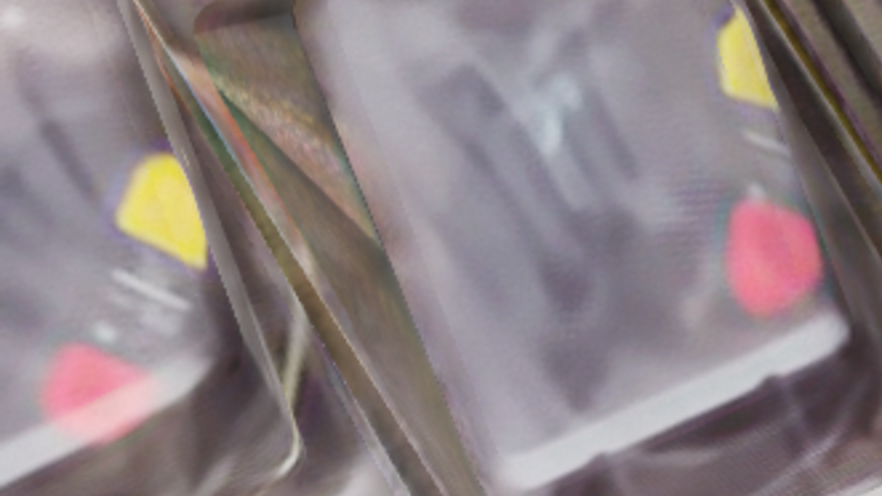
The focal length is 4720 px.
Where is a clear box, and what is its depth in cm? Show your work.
Location: (595, 265)
Endpoints: (357, 356), (809, 73)
Apparent size = √((809 − 357)² + (356 − 73)²) = 533 px
True size ≈ 8.6 cm
Depth = focal length × true size ÷ apparent size = 4720 × 8.6 ÷ 533 = 76.2 cm
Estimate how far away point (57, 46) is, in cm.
72.6
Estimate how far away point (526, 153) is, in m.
0.712
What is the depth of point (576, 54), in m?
0.719
